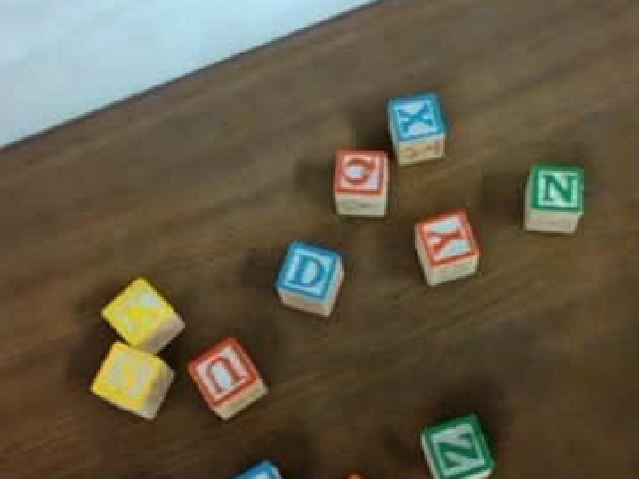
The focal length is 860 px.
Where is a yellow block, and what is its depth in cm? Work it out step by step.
Location: (118, 374)
Edges: (103, 364), (164, 395)
Apparent size = √((164 − 103)² + (395 − 364)²) = 68 px
Actual size ≈ 4.0 cm
Depth = focal length × actual size / apparent size = 860 × 4.0 / 68 = 50.6 cm
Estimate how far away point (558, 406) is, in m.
0.484
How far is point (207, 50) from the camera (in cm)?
57.9
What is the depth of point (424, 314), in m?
0.510
